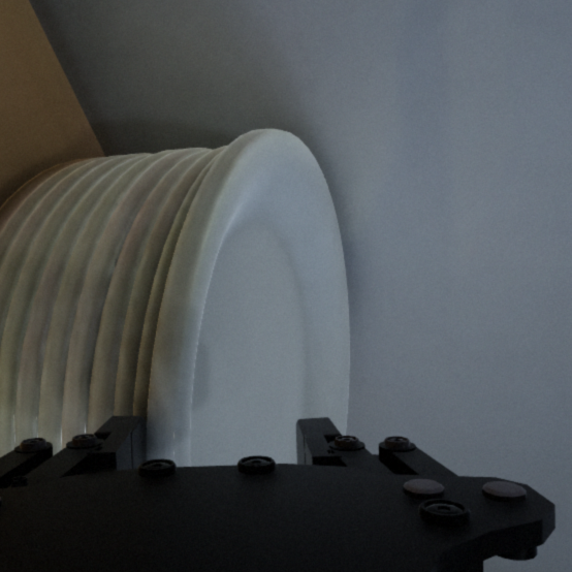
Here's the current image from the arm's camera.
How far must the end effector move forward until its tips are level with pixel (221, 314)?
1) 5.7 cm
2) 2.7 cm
1) 5.7 cm
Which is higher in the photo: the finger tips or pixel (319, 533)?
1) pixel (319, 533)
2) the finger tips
2) the finger tips
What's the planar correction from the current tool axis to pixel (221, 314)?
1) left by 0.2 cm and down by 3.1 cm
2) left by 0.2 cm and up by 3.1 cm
2) left by 0.2 cm and up by 3.1 cm
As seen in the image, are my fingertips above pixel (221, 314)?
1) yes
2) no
2) no
